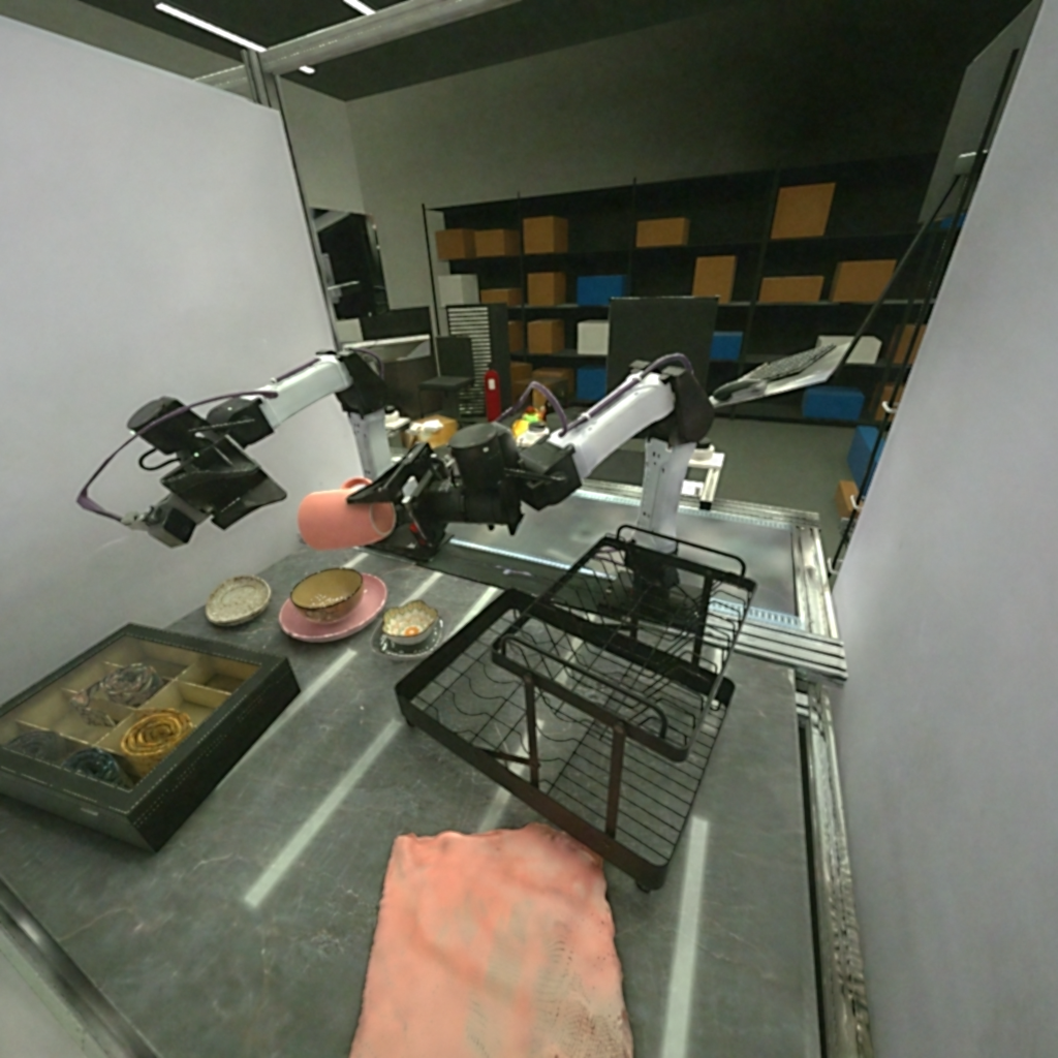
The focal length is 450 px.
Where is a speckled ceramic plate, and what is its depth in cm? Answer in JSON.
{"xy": [228, 605], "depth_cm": 92.1}
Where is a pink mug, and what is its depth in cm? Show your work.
Position in the image: (323, 531)
Opposite edges: (336, 489), (356, 546)
Span in pixels = √((356 - 336)² + (546 - 489)²) = 60 px
Actual span ≈ 8.1 cm
Depth = focal length × actual span / span in pixels = 450 × 8.1 / 60 = 60.8 cm
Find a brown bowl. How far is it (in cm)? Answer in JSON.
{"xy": [334, 592], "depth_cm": 93.0}
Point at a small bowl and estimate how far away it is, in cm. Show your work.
Position in the image: (413, 628)
Opposite edges: (383, 632), (438, 613)
Span in pixels = √((438 - 383)² + (632 - 613)²) = 58 px
Actual span ≈ 9.9 cm
Depth = focal length × actual span / span in pixels = 450 × 9.9 / 58 = 76.8 cm
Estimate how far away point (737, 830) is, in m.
0.531
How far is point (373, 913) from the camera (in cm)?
47.3
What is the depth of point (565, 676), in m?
0.743
